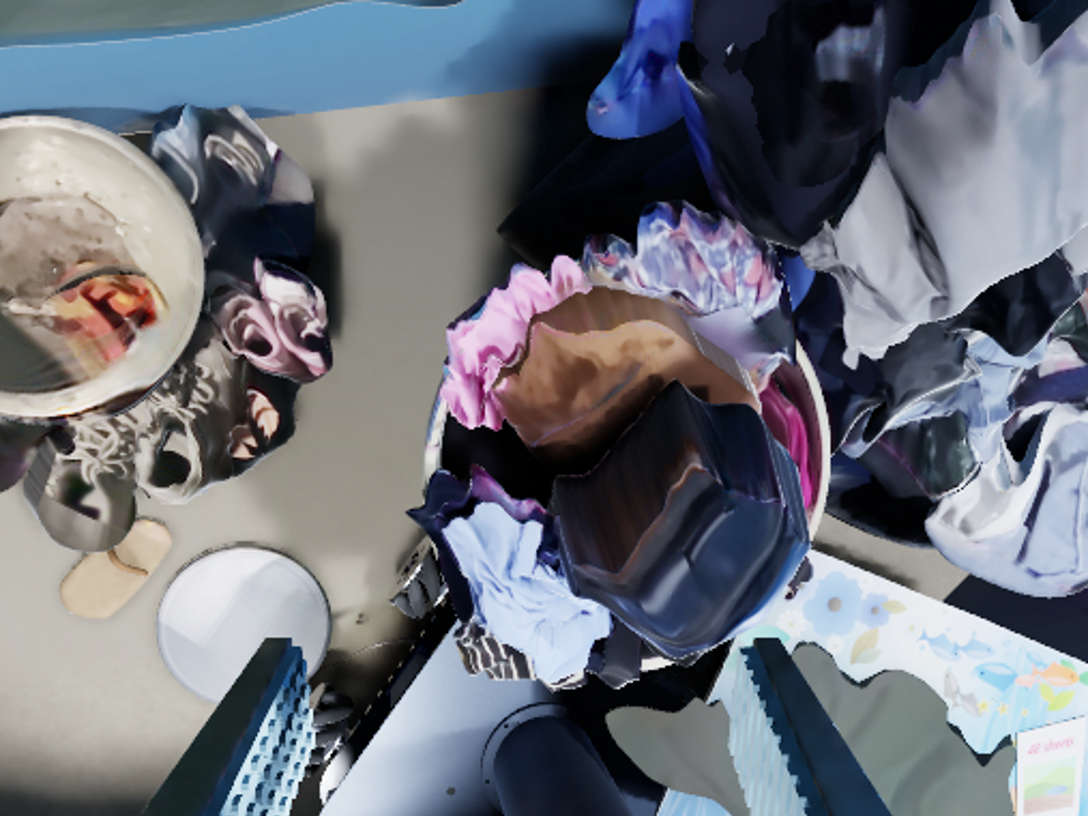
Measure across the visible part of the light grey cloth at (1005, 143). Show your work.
Real size ≈ 19.4 cm
Endpoints: (932, 55), (1078, 231)
Size in the image = sqrt((1078 - 932)^2 + (231 - 55)^2) = 229 px
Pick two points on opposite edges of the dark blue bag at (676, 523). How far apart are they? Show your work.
Real size ≈ 24.1 cm
Endpoints: (560, 562), (800, 482)
Size in the image = sqrt((800 - 560)^2 + (562 - 482)^2) = 253 px
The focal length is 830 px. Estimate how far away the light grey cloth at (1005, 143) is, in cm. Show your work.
Distance from the camera = focal length * real size / size in the image = 830 * 19.4 / 229 = 70.3 cm
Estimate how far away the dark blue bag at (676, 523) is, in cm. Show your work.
Distance from the camera = focal length * real size / size in the image = 830 * 24.1 / 253 = 79.1 cm
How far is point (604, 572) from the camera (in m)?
0.756
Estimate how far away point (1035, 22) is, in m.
0.615
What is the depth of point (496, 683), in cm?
123.4
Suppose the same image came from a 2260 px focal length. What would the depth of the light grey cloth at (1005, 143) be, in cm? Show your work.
Distance from the camera = focal length * real size / size in the image = 2260 * 19.4 / 229 = 191.5 cm
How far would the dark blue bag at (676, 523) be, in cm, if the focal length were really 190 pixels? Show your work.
Distance from the camera = focal length * real size / size in the image = 190 * 24.1 / 253 = 18.1 cm
